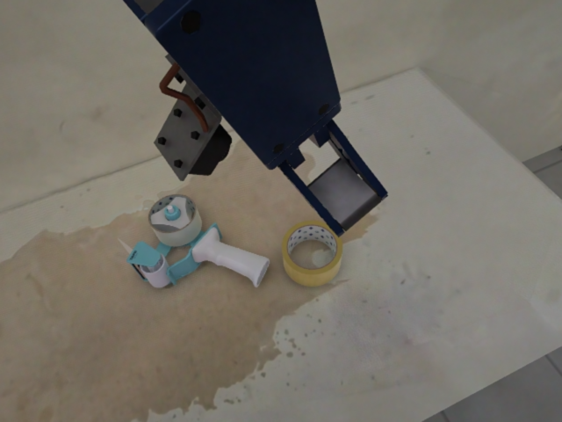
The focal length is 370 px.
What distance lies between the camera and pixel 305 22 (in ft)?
0.339

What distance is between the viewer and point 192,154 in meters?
0.161

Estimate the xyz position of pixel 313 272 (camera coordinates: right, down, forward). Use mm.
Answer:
(48, 93, 549)

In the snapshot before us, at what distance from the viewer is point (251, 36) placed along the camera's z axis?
96 mm

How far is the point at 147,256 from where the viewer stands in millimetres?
561

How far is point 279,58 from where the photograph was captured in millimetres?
108

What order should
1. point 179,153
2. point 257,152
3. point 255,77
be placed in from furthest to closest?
point 179,153, point 257,152, point 255,77

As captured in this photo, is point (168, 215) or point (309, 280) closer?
point (309, 280)

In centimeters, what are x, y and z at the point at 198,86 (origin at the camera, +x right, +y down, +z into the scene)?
(-2.2, -3.3, 9.7)

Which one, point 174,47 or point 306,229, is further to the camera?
point 306,229

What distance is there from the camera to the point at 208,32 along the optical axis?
87 mm

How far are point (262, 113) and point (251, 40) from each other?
2.8 cm

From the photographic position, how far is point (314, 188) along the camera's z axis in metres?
0.181

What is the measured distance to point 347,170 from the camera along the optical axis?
179 mm

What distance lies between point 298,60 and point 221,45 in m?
0.029

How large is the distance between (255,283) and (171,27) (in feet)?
1.637

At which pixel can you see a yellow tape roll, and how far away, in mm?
(291, 268), 559 mm

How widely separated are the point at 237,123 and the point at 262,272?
485mm
